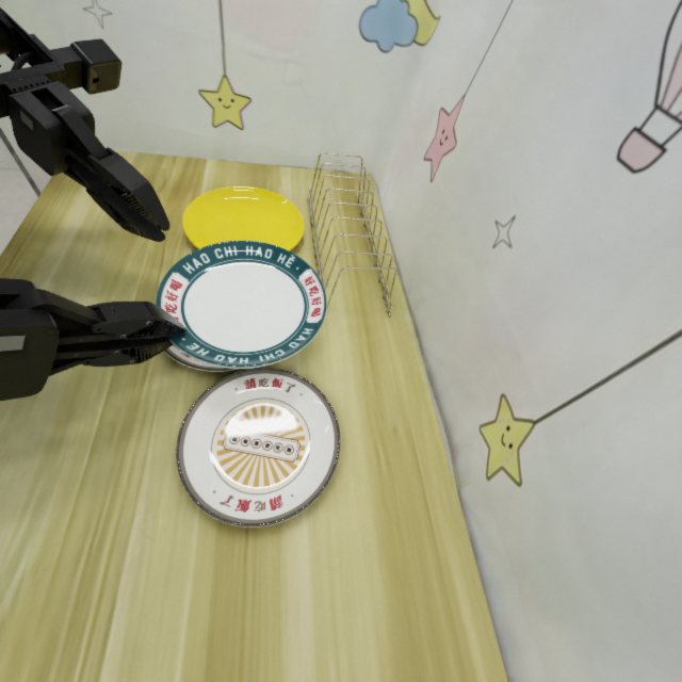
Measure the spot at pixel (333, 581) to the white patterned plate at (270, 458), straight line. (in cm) 13.6 centimetres
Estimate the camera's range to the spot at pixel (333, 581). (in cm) 33.3 centimetres
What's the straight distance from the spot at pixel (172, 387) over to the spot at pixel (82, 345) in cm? 12.7 centimetres
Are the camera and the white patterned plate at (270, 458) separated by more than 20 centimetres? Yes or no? Yes
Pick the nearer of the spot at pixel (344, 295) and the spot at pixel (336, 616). The spot at pixel (336, 616)
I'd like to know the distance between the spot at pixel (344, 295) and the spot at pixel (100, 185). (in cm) 34.6 centimetres
